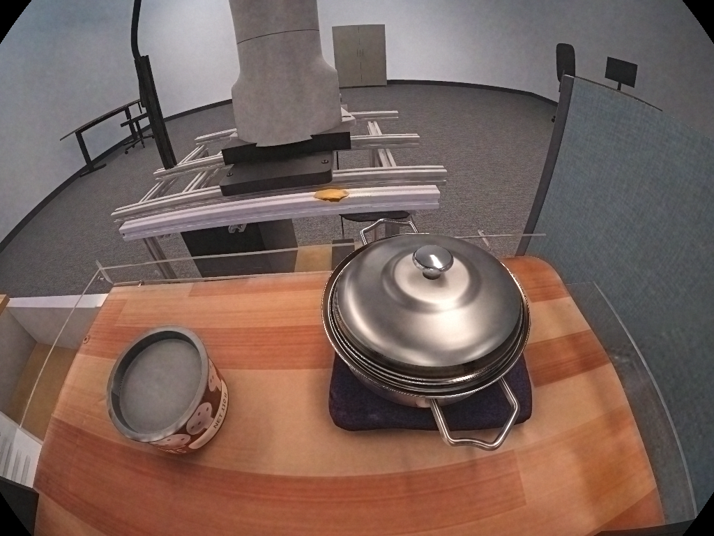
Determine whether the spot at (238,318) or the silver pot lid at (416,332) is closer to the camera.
the silver pot lid at (416,332)
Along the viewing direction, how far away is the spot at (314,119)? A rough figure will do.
around 33 centimeters
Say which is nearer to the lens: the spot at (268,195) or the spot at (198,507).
the spot at (198,507)
